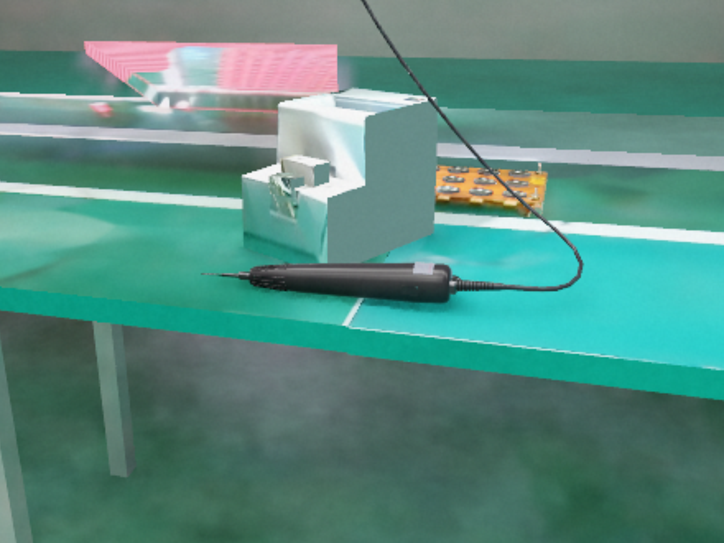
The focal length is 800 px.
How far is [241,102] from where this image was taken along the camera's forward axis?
5.288 ft

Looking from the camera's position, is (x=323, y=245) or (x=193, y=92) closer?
(x=323, y=245)

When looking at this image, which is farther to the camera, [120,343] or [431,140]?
[120,343]

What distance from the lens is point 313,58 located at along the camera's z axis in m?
2.121

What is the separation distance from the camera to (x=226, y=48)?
2.368 metres

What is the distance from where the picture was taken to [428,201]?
885 millimetres

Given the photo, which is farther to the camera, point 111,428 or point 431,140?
point 111,428

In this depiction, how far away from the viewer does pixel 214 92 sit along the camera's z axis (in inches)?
63.68

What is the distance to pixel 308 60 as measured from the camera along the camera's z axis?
6.849 ft

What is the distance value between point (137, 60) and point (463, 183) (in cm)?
138.1

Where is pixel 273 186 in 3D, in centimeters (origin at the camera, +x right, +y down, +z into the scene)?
(-8.8, -8.5, 79.4)

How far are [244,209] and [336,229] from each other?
4.71 inches

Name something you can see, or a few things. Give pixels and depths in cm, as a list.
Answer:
- grey screw feeder [329, 199]: 76.0 cm
- black screwdriver cable [484, 285]: 70.3 cm
- black electric screwdriver [361, 275]: 71.8 cm

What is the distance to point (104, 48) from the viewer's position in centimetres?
239.5

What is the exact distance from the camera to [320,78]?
177.5 cm

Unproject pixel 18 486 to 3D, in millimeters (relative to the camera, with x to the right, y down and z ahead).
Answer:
(-563, 353, 1286)

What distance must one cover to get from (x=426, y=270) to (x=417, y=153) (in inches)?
7.34
